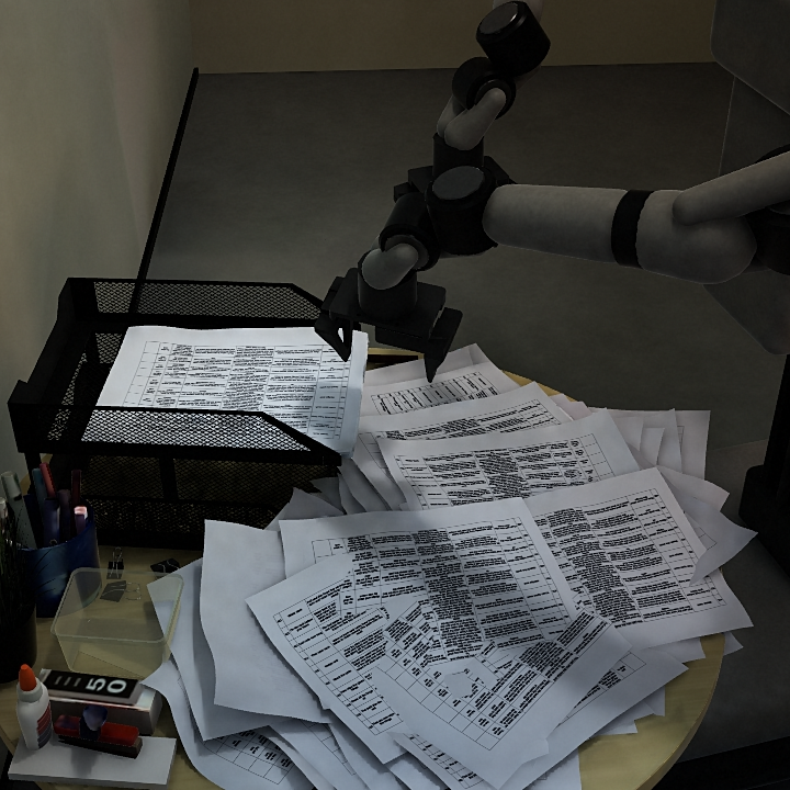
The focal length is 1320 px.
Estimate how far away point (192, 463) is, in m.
1.557
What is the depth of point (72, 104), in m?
2.154
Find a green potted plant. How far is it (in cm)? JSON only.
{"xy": [3, 604], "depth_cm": 123.7}
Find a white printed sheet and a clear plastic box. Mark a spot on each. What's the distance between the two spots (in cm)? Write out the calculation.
White printed sheet: pixel (353, 641), depth ≈ 127.6 cm
Clear plastic box: pixel (91, 639), depth ≈ 125.0 cm
Offset in the image plane ≈ 25.0 cm
Depth offset = 127.6 − 125.0 = 2.6 cm
Distance = √(offset in the image plane² + depth offset²) = √(25.0² + 2.6²) = 25.1 cm
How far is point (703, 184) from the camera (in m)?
1.012
